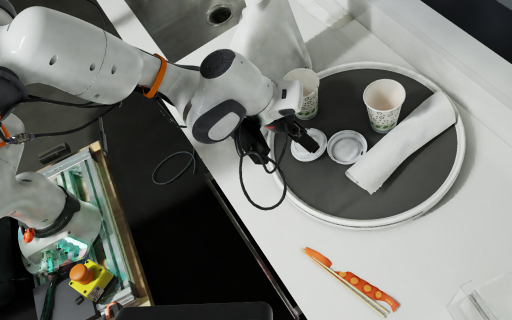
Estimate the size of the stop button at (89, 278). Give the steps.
Actual span ≈ 10.1 cm
Edge pixels: (73, 267), (106, 291)
Apparent span = √((106 − 73)² + (291 − 267)²) = 41 px
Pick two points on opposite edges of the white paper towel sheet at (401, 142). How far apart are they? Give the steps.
Actual span ≈ 6.8 cm
Edge pixels: (391, 130), (411, 153)
Apparent span = √((411 − 391)² + (153 − 130)²) = 30 px
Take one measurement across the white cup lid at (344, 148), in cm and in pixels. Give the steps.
Actual span ≈ 9.1 cm
Edge pixels: (333, 160), (359, 133)
Apparent span = √((359 − 333)² + (160 − 133)²) = 37 px
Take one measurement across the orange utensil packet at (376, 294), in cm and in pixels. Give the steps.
Actual span ≈ 13.0 cm
Edge pixels: (340, 271), (396, 307)
Apparent span = √((396 − 340)² + (307 − 271)²) = 67 px
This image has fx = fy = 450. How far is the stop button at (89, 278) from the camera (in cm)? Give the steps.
Distance from the camera = focal length × actual span / apparent span = 450 × 10.1 / 41 = 110.9 cm
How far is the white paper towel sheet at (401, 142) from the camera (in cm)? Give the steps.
Distance from the camera = focal length × actual span / apparent span = 450 × 6.8 / 30 = 102.0 cm
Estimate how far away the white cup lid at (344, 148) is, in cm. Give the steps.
Distance from the camera = focal length × actual span / apparent span = 450 × 9.1 / 37 = 110.7 cm
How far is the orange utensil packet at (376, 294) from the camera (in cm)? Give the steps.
Distance from the camera = focal length × actual span / apparent span = 450 × 13.0 / 67 = 87.3 cm
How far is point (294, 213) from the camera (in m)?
1.039
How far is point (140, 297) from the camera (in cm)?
110.1
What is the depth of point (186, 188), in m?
2.165
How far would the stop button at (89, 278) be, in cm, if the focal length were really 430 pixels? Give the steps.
Distance from the camera = focal length × actual span / apparent span = 430 × 10.1 / 41 = 105.9 cm
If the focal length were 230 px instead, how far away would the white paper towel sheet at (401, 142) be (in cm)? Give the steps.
Distance from the camera = focal length × actual span / apparent span = 230 × 6.8 / 30 = 52.1 cm
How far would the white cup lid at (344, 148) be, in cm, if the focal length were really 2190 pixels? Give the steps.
Distance from the camera = focal length × actual span / apparent span = 2190 × 9.1 / 37 = 538.6 cm
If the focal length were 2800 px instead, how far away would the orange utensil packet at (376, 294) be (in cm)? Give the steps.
Distance from the camera = focal length × actual span / apparent span = 2800 × 13.0 / 67 = 543.3 cm
